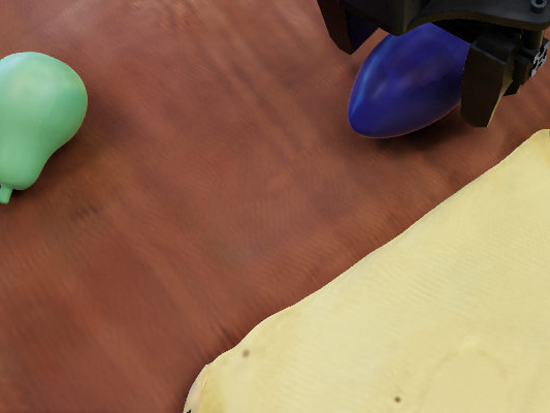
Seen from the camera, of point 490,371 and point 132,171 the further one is point 132,171.
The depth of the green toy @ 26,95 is forty-four centimetres.
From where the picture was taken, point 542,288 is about forty-two centimetres away.
